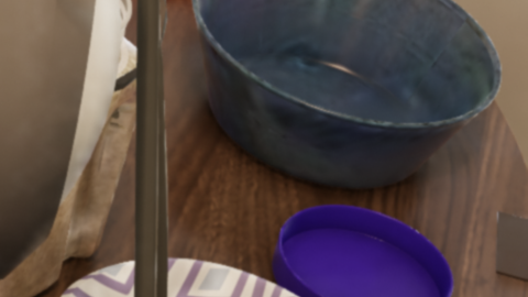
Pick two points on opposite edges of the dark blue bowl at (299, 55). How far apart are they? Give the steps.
Real size ≈ 16.4 cm
Opposite edges: (196, 22), (475, 115)
Apparent size = √((475 − 196)² + (115 − 22)²) = 294 px
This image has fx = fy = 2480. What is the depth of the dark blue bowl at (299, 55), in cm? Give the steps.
Distance from the camera = focal length × real size / apparent size = 2480 × 16.4 / 294 = 138.3 cm
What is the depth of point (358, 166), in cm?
130.9
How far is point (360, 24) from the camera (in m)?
1.419
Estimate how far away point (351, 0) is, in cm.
141.8
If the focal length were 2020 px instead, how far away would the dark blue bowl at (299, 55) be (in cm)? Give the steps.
Distance from the camera = focal length × real size / apparent size = 2020 × 16.4 / 294 = 112.7 cm
